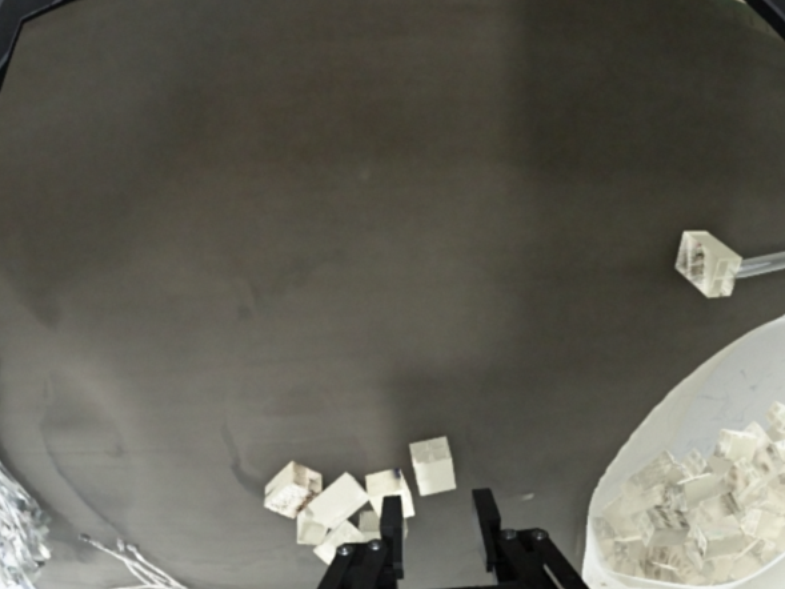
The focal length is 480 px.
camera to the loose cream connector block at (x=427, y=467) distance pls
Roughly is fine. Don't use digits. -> twenty-one centimetres
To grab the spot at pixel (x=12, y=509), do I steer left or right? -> left
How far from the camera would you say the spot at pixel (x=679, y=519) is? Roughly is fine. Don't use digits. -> twenty-two centimetres
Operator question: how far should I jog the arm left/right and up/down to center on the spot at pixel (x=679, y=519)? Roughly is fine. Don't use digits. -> right fourteen centimetres, then down five centimetres
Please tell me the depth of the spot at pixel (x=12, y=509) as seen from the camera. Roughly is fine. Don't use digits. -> nineteen centimetres
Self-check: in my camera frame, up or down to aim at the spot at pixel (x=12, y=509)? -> down
